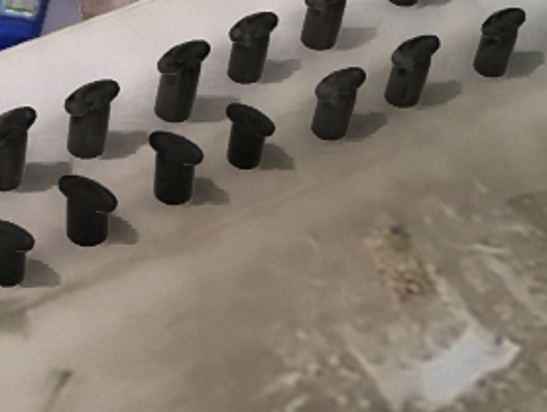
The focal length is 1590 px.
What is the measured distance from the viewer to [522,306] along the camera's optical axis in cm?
39.3

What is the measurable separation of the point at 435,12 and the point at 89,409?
0.550ft

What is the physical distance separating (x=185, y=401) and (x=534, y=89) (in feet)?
0.471

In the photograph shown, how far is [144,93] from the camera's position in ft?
1.392

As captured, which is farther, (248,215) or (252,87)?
(252,87)

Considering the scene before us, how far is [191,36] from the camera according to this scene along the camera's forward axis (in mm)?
441

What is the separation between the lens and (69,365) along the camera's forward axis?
0.365m

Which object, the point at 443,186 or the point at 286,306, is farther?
the point at 443,186

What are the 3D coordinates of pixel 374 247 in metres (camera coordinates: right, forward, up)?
(0.025, 0.399, -0.010)

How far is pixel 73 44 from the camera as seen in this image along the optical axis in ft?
1.421

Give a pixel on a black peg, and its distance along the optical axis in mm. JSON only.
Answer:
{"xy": [14, 129], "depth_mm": 381}

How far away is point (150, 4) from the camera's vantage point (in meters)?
0.447

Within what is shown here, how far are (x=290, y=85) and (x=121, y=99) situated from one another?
47 millimetres

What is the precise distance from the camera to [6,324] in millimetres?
370

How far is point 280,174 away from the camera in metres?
0.411

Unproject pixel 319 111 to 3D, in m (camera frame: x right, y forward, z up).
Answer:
(0.012, 0.415, 0.025)

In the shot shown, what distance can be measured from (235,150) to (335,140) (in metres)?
0.030
